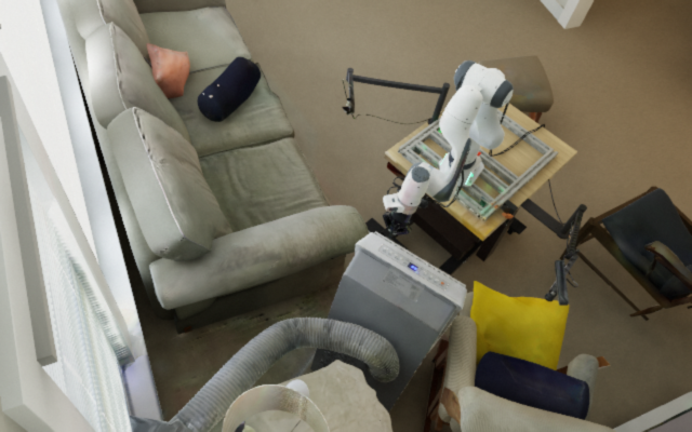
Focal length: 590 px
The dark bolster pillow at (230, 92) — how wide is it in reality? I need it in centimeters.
Around 19 cm across.
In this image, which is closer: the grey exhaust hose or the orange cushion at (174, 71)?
The grey exhaust hose is nearer the lens.
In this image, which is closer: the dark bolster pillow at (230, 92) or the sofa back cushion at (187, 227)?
The sofa back cushion.
